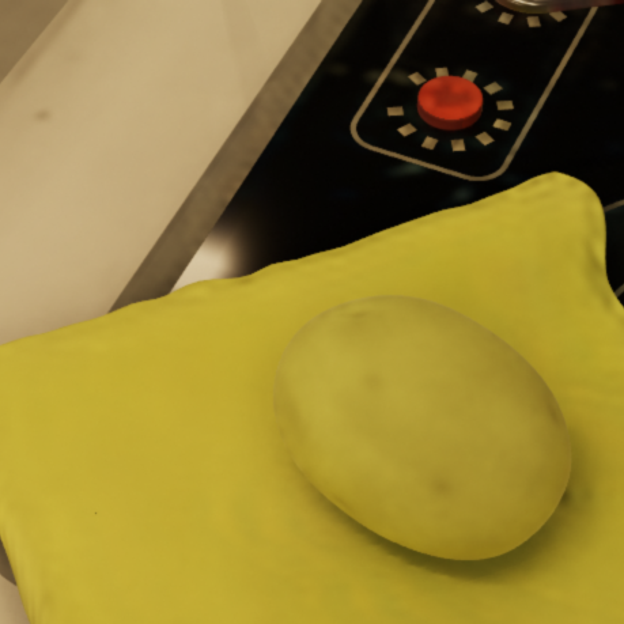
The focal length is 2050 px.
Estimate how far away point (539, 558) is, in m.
0.303
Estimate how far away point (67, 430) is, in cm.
31.8
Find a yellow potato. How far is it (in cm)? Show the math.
Pixel: (415, 403)
Opposite edges: (292, 338), (553, 512)
Apparent size = sqrt((553 - 292)^2 + (512 - 338)^2) = 314 px
Real size ≈ 4.4 cm
Depth = focal length * real size / apparent size = 2050 * 4.4 / 314 = 28.7 cm
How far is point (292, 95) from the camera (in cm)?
37.5
